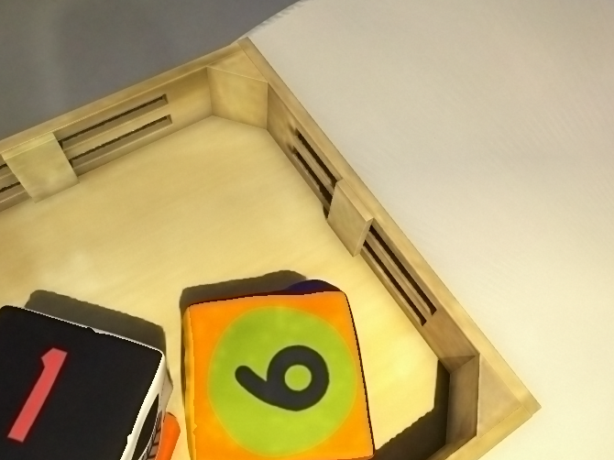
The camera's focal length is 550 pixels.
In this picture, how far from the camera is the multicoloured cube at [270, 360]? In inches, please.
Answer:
I'd say 9.4 inches.
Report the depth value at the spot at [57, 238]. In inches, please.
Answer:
13.4 inches or so.
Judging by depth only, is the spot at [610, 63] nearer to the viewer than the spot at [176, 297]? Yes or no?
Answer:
No
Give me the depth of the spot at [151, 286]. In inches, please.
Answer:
13.1 inches.
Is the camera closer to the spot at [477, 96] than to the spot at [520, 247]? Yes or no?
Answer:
No
